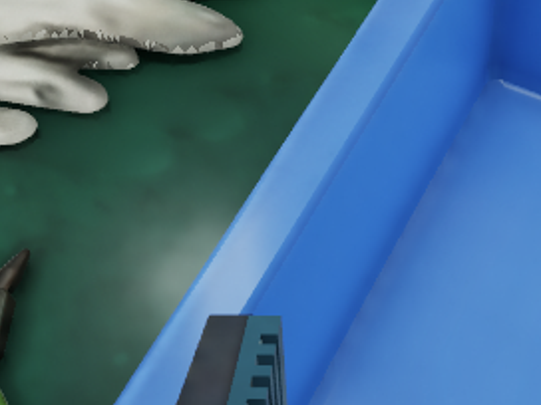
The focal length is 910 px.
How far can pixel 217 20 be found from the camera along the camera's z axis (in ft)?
1.092

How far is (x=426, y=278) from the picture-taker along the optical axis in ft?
0.909

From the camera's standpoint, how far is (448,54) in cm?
26.2

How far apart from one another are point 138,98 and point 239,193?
5.5 cm

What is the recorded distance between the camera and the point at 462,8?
25.8 centimetres

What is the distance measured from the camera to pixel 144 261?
296mm

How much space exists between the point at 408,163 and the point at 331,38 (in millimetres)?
85

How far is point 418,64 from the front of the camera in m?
0.241

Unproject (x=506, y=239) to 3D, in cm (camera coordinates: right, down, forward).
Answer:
(7.5, 1.2, 28.1)

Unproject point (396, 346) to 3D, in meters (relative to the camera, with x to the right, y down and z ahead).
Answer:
(0.038, 0.043, 0.267)

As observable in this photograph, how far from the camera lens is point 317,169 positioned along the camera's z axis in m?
0.215

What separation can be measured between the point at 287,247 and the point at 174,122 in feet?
0.418

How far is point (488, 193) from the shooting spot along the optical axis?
0.290 metres

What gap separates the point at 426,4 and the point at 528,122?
3.30 inches

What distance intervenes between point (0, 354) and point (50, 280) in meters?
0.028

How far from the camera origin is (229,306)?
0.654 feet

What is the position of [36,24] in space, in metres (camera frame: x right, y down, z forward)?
(-0.081, -0.062, 0.333)

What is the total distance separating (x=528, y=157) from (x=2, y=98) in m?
0.182
